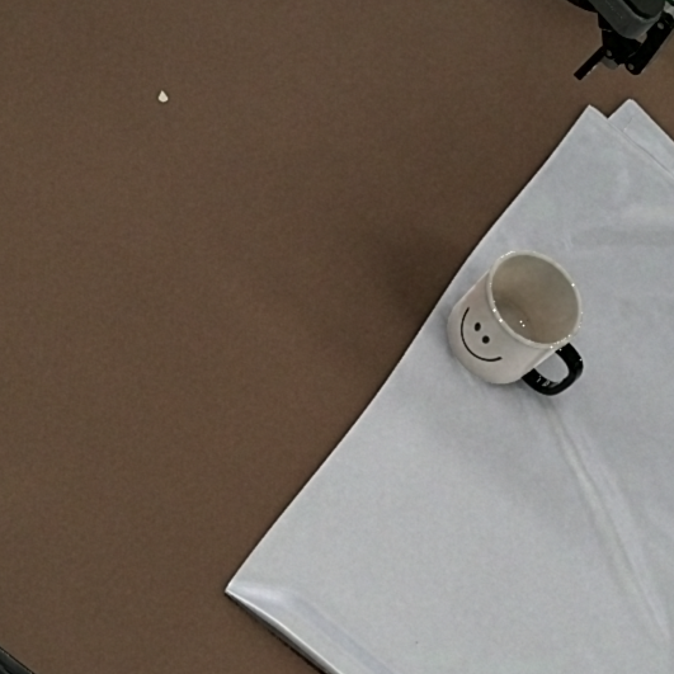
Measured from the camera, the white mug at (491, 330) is 8.2 feet away.
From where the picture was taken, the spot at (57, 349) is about 7.9 feet away.
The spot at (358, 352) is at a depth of 8.3 feet.
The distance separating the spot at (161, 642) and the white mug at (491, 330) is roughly 1.4 feet.
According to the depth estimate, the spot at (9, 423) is 7.7 feet from the camera.
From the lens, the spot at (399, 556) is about 8.0 feet away.
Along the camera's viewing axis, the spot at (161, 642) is 7.6 feet out.
